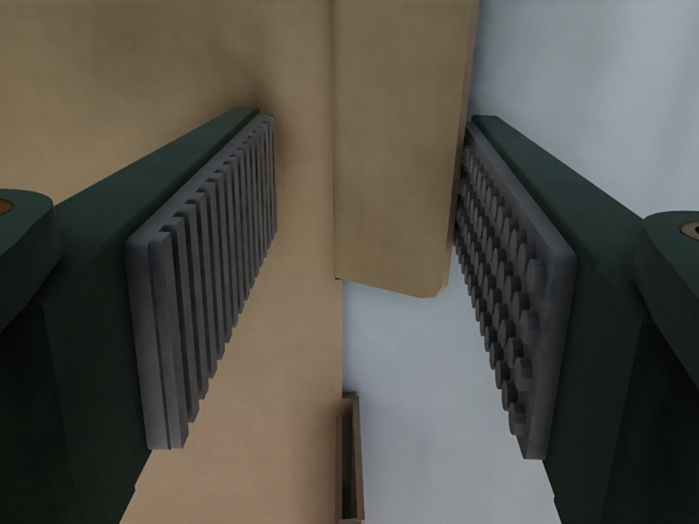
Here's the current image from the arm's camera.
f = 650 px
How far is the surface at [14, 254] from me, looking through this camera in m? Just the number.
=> 0.039
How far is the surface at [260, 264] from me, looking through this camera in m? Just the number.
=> 0.107
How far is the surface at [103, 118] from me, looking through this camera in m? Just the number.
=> 0.127
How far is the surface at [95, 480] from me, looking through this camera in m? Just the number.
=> 0.051
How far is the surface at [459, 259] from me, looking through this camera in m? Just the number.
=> 0.105
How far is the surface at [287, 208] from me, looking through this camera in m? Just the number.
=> 0.139
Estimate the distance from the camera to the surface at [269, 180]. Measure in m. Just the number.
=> 0.112
